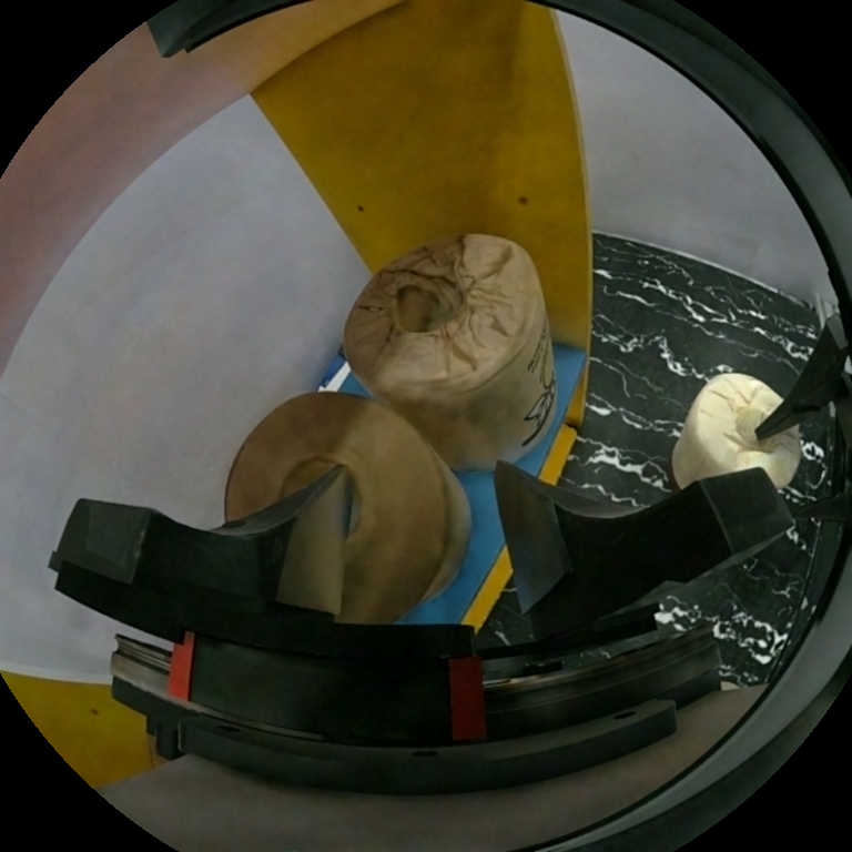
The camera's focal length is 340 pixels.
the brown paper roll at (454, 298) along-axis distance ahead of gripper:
0.081 meters
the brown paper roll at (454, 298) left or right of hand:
right
